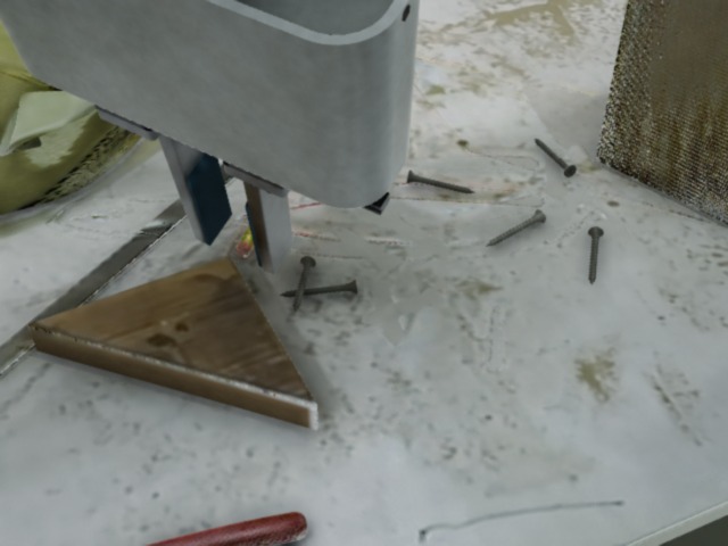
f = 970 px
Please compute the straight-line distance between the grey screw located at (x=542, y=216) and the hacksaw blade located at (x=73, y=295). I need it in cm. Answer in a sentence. Between the grey screw located at (x=542, y=216) and the hacksaw blade located at (x=73, y=295), the distance is 24.0 cm.
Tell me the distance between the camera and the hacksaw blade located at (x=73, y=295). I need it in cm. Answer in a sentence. The z-distance from the camera to the hacksaw blade located at (x=73, y=295) is 46.4 cm.
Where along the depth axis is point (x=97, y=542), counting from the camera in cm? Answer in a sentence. The camera is separated from point (x=97, y=542) by 37.3 cm.
